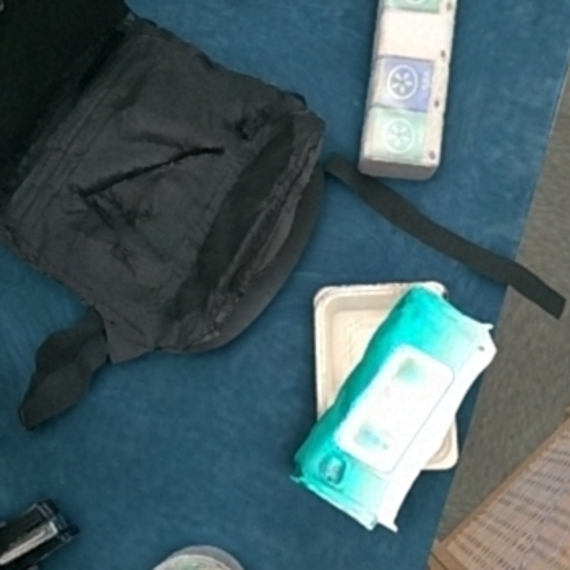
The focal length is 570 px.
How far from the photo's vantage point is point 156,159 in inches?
23.19

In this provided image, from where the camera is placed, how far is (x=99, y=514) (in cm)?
56.4

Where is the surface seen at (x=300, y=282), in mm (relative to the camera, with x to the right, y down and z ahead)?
(15, -2, 610)

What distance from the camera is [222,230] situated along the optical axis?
0.57 m

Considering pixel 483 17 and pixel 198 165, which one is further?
pixel 483 17

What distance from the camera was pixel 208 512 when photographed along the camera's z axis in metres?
0.56

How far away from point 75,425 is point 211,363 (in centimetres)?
15.7

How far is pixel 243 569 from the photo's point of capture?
552 mm

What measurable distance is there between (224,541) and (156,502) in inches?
3.12

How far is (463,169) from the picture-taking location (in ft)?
2.07

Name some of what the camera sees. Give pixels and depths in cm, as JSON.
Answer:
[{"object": "black backpack", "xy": [159, 204], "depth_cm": 58.3}]

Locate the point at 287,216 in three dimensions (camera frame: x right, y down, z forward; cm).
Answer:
(0.1, -6.5, 55.5)

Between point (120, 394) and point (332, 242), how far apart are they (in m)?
0.28

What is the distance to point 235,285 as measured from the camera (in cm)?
55.1

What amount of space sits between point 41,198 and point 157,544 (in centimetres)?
37.1

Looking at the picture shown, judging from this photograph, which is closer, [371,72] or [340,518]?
[340,518]

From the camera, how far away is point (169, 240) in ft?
1.89

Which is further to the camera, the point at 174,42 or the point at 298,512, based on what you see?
the point at 174,42
